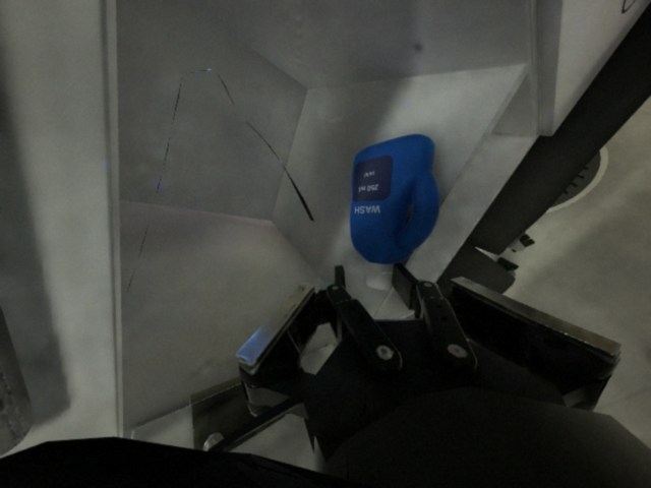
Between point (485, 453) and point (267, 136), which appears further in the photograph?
point (267, 136)

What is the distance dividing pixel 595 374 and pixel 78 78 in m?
0.155

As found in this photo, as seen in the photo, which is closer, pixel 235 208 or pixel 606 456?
pixel 606 456

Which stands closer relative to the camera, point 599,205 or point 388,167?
point 388,167

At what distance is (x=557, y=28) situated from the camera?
0.100 meters

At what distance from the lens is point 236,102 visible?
0.865 feet

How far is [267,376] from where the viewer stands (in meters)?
0.069

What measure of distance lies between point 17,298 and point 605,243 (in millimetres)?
827

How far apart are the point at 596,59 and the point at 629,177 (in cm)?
54.3

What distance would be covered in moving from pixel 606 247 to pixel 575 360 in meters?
0.686

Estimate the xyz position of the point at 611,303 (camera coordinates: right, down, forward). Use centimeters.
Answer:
(65.8, 13.7, 43.3)

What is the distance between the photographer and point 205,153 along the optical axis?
273 mm

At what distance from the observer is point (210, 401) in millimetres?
94

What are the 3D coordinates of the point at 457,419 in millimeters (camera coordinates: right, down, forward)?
(23, 31, 33)

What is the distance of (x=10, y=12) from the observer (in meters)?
0.025

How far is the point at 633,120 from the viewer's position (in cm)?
42.3

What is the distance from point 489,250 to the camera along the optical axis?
11.46 inches
